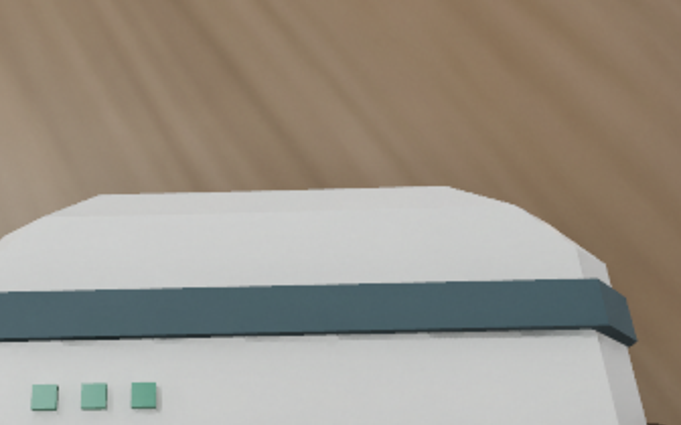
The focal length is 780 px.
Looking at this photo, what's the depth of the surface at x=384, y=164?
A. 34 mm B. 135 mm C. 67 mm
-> B
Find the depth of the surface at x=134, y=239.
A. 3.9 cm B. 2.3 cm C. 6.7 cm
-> C
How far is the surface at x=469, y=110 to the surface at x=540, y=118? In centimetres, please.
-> 1.2 cm
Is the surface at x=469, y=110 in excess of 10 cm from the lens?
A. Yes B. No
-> A
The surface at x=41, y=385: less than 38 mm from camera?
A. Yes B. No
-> B
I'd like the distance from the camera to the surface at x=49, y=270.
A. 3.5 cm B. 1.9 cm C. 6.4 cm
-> C
